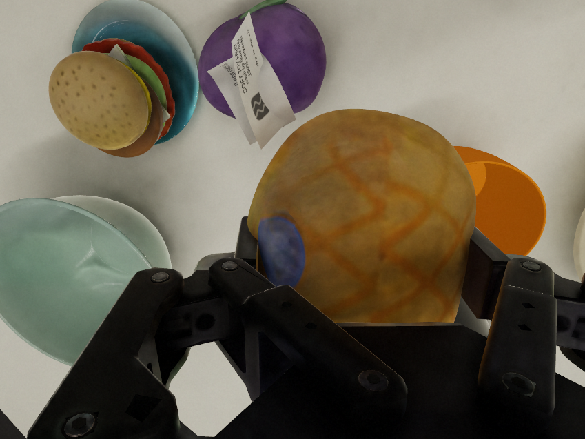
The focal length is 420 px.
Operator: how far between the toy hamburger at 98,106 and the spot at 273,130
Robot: around 17.2 cm
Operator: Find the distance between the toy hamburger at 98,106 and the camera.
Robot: around 27.3 cm
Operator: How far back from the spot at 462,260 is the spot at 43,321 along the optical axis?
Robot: around 23.8 cm
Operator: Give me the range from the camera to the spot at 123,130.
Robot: around 28.5 cm
